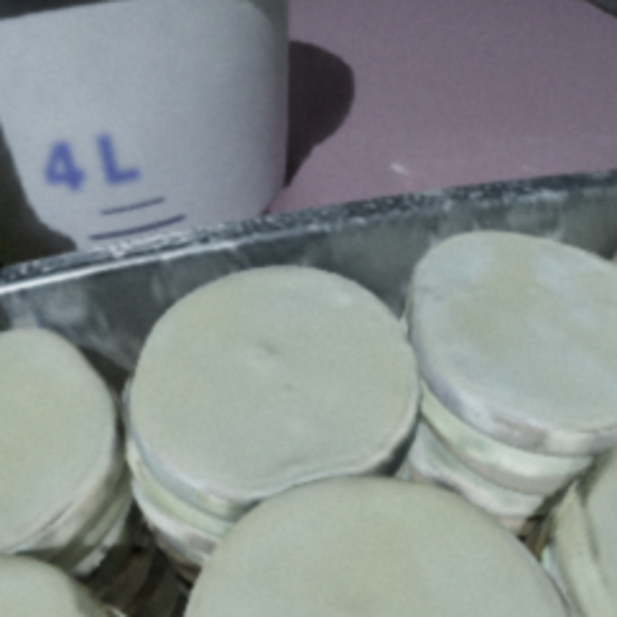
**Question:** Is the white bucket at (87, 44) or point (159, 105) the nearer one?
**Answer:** The white bucket at (87, 44).

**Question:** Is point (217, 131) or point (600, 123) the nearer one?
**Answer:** Point (217, 131).

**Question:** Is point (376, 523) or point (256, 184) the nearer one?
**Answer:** Point (376, 523).

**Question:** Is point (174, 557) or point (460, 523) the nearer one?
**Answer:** Point (460, 523).

